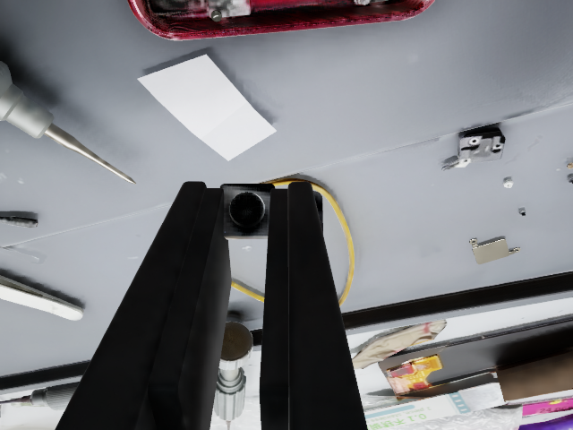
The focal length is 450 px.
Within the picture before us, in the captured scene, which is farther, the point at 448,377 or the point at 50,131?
the point at 448,377

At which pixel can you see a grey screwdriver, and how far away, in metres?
(20, 104), 0.107 metres

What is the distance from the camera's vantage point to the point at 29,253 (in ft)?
0.530

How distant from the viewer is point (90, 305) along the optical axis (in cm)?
18.4

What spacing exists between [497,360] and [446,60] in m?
0.163

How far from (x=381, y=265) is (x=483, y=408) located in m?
0.121

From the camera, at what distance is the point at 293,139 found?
12.6 centimetres

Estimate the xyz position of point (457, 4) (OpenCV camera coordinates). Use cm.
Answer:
(3.8, -4.7, 10.1)

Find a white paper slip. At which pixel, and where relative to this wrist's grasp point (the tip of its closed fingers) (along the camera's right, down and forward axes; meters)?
(203,86), offset (-0.014, -0.036, 0.027)

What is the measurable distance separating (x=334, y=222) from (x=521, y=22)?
77 millimetres

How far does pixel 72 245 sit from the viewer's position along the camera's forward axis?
0.159 m

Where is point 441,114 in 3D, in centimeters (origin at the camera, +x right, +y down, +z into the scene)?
(4.2, -2.7, 12.1)

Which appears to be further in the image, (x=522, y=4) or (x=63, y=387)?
(x=63, y=387)

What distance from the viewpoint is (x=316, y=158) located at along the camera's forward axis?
0.131 m

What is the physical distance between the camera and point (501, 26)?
10.5 centimetres

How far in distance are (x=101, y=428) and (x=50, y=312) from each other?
0.522ft

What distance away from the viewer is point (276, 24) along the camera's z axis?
97 millimetres

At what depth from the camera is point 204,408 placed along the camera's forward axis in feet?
0.199

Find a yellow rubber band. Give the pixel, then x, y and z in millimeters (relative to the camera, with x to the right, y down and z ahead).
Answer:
(347, 235), at (21, 7, 152)

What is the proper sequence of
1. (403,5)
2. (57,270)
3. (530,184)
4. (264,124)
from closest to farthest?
(403,5) < (264,124) < (530,184) < (57,270)
